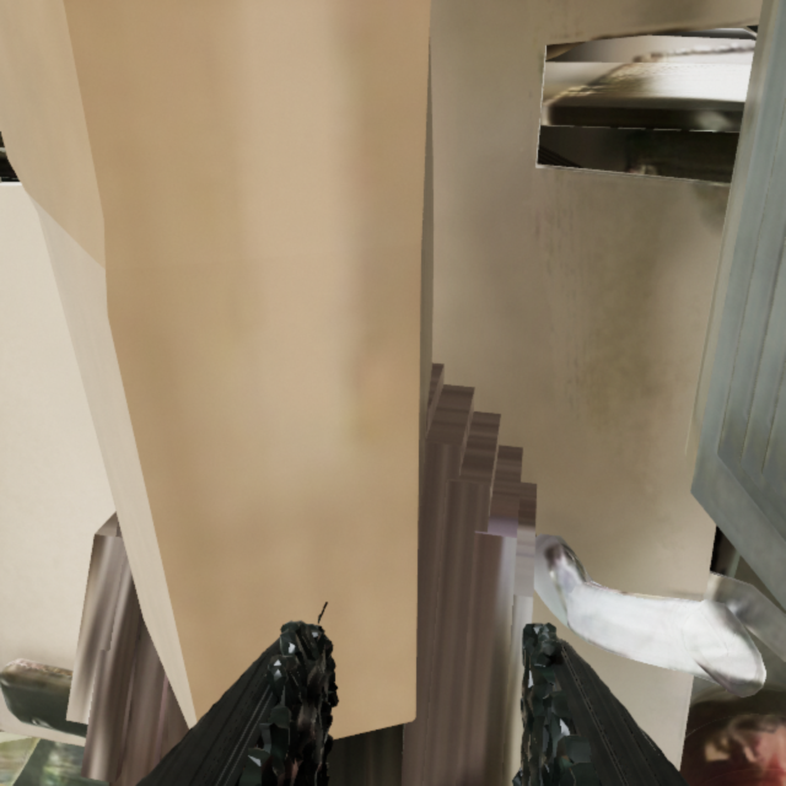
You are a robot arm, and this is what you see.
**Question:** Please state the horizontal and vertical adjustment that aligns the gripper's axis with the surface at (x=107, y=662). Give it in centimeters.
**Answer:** Go 7 centimeters left and 6 centimeters down.

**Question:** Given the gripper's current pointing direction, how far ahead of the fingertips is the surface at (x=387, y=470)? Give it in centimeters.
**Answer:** Approximately 3 centimeters.

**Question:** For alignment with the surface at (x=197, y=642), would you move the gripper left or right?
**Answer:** Left, that's it.

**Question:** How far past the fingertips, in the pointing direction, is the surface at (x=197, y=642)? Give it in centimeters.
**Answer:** Roughly 2 centimeters.

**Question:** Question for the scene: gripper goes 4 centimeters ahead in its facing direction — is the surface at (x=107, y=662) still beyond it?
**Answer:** yes

